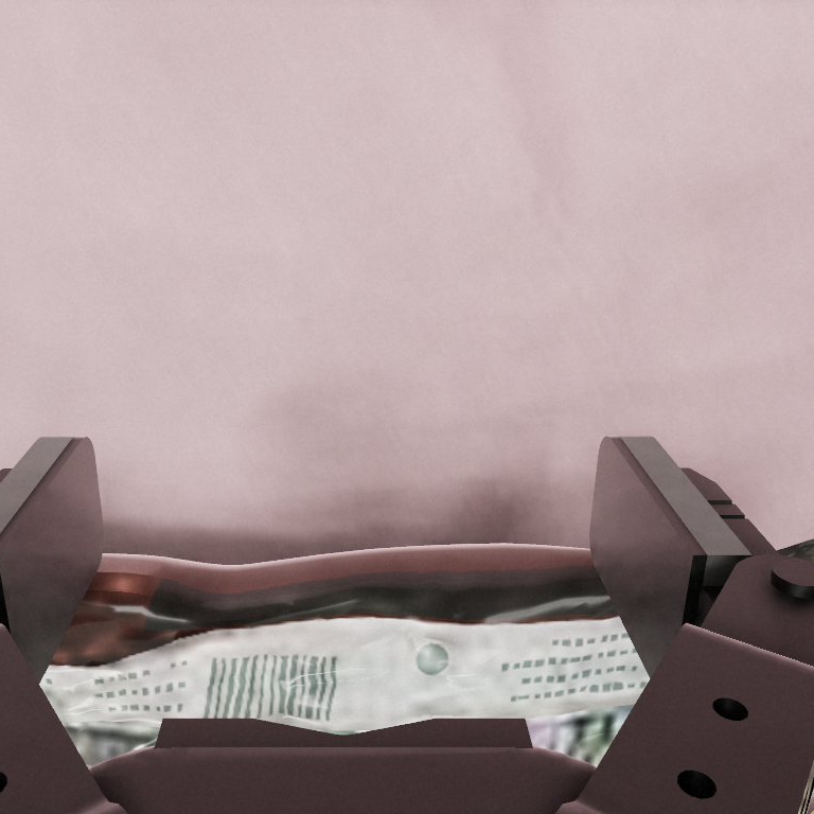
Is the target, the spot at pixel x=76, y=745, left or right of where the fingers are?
Confirmed: left.

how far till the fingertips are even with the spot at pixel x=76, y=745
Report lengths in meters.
About 0.010 m.

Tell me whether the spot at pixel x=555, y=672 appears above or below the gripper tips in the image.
In the image, the spot at pixel x=555, y=672 is below the gripper tips.

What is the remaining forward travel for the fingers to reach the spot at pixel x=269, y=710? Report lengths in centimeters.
About 0.9 cm, forward only.

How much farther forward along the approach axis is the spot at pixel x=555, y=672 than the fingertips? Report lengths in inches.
About 0.3 in, forward only.

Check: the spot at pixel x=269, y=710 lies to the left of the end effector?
yes

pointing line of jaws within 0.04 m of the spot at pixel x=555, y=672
no

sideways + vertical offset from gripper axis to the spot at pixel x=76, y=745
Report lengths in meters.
Shift 0.053 m left and 0.063 m down.

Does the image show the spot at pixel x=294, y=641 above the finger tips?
No.

